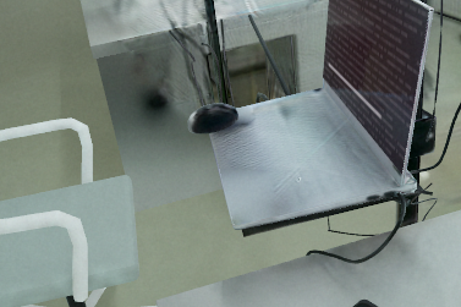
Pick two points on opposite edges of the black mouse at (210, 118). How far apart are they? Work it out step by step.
Physical size ≈ 9.5 cm
Edge pixels: (188, 123), (238, 113)
Size in the image = √((238 − 188)² + (123 − 113)²) = 51 px
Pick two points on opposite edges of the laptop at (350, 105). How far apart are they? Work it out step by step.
Physical size ≈ 34.5 cm
Edge pixels: (269, 223), (423, 2)
Size in the image = √((423 − 269)² + (223 − 2)²) = 269 px
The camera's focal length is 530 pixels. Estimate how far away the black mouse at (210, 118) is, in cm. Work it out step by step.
Depth = focal length × physical size / size in the image = 530 × 9.5 / 51 = 98.7 cm
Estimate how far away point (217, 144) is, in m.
0.939
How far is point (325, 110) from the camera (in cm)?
96.0
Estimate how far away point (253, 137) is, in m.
0.933
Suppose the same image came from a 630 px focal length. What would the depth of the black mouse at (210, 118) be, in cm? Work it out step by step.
Depth = focal length × physical size / size in the image = 630 × 9.5 / 51 = 117.4 cm
